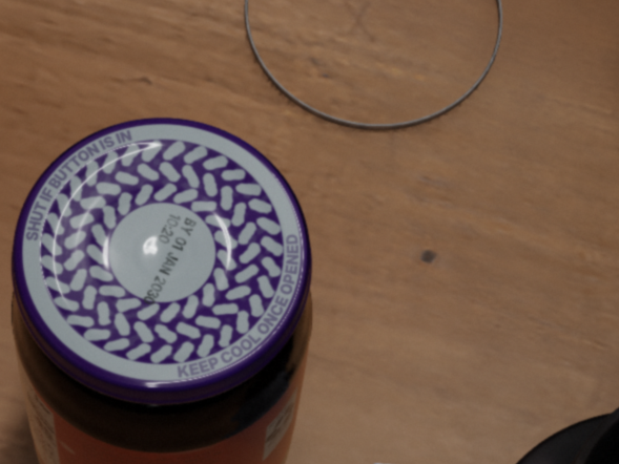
Tell me the distance from the viewpoint to the thin ring @ 418,122. Use centimetres. -> 62.2 cm
Which one is closer up, point 323,121 or point 52,367? -> Point 52,367
Point 145,211 and point 554,368: which one is nearer to the camera? -> Point 145,211
Tell me how far into the scene point 594,29 sits, measured from the camera. Use centimetres. -> 64.2 cm
Estimate the distance between the camera and point 543,306. Use centimetres. -> 60.4 cm
What depth does the camera see point 131,17 at, in centimetres? -> 63.3 cm
